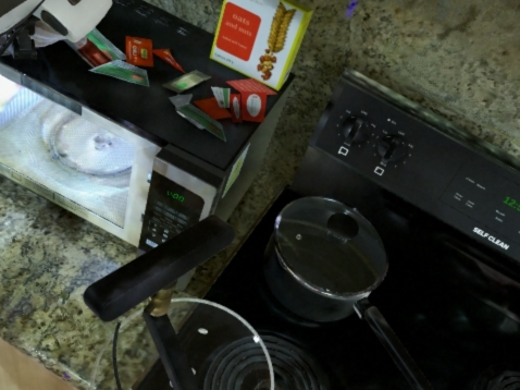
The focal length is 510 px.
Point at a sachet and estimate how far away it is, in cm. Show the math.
Position in the image: (201, 121)
Opposite edges: (181, 105), (223, 132)
Apparent size = sqrt((223 - 181)^2 + (132 - 105)^2) = 50 px
Physical size: about 7.5 cm
Distance = focal length * physical size / apparent size = 510 * 7.5 / 50 = 76.5 cm
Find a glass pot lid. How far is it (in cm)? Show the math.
Position in the image: (325, 245)
Opposite edges: (278, 215), (383, 278)
Apparent size = sqrt((383 - 278)^2 + (278 - 215)^2) = 122 px
Physical size: about 20.2 cm
Distance = focal length * physical size / apparent size = 510 * 20.2 / 122 = 84.4 cm
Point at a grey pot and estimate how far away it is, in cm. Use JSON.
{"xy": [279, 276], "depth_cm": 83.6}
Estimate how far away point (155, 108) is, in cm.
76.6
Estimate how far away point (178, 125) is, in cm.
75.6
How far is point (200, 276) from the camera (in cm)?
93.8
